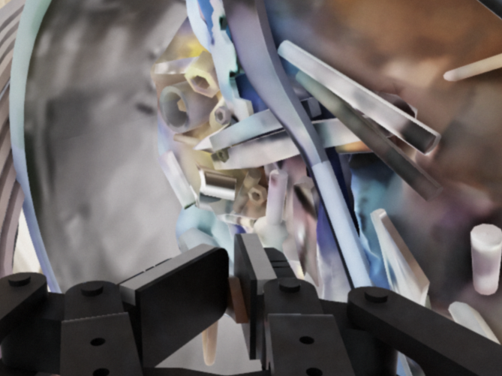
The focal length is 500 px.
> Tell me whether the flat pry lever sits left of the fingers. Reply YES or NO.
NO
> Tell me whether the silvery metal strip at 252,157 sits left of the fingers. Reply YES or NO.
NO
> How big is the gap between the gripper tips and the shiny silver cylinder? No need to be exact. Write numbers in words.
Fifteen centimetres
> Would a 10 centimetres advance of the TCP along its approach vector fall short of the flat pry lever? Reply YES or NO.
NO
